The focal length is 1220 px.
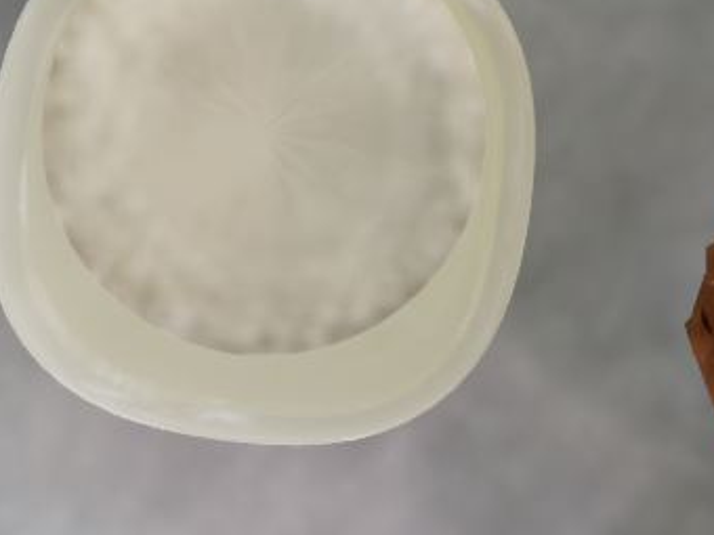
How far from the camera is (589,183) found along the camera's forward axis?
26.5 cm

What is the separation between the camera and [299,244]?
0.274 ft

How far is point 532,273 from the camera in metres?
0.265

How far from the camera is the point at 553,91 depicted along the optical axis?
0.867 ft

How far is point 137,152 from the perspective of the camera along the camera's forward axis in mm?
83

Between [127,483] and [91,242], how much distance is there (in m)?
0.187

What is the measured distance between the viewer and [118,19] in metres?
0.082

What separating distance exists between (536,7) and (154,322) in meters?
0.196

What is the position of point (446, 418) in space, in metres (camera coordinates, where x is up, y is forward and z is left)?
(-0.032, 0.265, -0.019)

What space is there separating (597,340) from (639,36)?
0.066m

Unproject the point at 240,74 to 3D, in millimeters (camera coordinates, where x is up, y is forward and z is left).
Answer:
(13, 83, 8)

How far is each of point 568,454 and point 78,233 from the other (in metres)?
0.200

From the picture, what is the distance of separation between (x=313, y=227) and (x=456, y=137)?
0.012m

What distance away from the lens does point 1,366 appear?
0.258 m

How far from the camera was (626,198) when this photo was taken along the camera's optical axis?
0.266m

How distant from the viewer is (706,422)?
269mm

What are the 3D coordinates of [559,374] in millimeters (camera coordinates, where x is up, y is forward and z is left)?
(-23, 266, -43)
